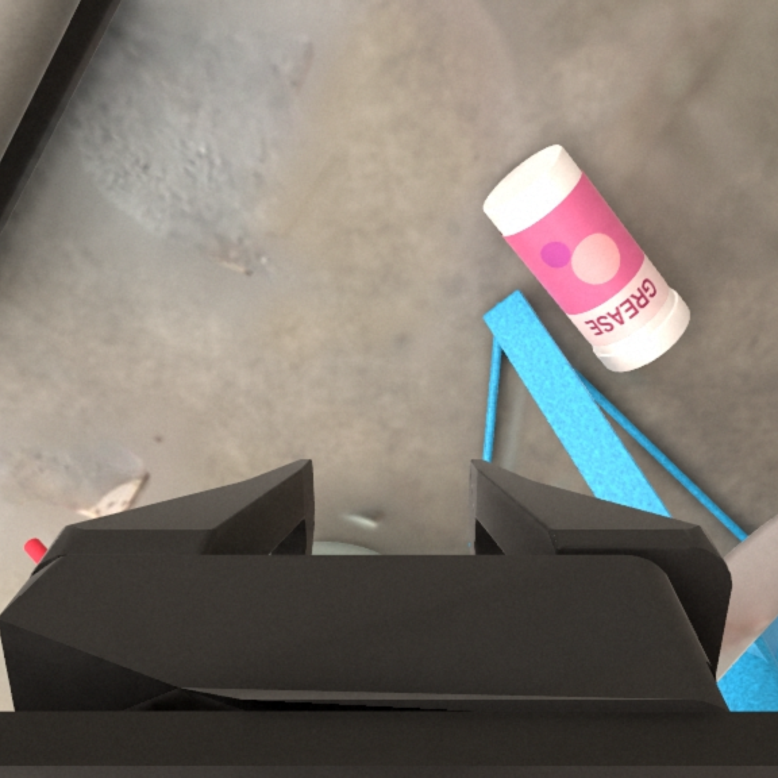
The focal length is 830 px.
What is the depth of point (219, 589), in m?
0.087
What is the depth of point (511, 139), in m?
0.815
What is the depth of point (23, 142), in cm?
72.3
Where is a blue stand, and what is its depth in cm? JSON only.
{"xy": [542, 377], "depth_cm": 83.2}
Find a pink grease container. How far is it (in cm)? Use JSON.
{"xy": [593, 285], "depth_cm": 77.7}
